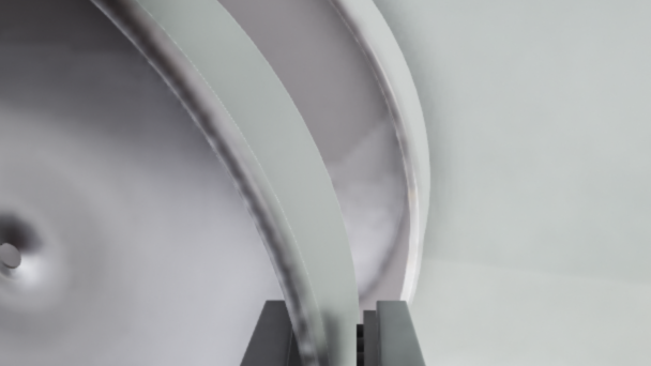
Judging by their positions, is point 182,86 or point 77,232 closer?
point 182,86

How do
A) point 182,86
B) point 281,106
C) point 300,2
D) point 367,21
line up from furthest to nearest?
1. point 300,2
2. point 367,21
3. point 281,106
4. point 182,86

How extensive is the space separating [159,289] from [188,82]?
6.9 cm

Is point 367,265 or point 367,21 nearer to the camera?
point 367,21

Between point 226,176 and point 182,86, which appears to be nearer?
point 182,86

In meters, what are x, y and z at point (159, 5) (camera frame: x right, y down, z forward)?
(-0.022, -0.023, 0.105)

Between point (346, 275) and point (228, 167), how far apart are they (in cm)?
3.5

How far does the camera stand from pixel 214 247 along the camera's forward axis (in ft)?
0.480

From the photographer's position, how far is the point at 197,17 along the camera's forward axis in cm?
11.1

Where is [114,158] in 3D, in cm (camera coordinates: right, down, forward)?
(-3.8, -0.4, 14.6)

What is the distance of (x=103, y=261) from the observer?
15.6cm

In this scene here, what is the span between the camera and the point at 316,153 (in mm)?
122

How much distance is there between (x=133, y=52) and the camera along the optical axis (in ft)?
0.452

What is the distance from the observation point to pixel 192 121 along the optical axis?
139 millimetres

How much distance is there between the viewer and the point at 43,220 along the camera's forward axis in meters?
0.158

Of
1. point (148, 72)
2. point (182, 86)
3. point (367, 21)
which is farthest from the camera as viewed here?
point (367, 21)

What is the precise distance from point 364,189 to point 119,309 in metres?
0.077

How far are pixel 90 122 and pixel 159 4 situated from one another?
4.6 cm

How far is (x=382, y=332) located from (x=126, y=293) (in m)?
0.063

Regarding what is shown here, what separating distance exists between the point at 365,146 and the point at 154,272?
75mm

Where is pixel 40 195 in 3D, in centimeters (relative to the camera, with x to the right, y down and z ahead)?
(-5.5, 0.2, 15.6)

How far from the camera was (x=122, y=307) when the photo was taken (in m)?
0.158

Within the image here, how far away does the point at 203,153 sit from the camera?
5.52 inches
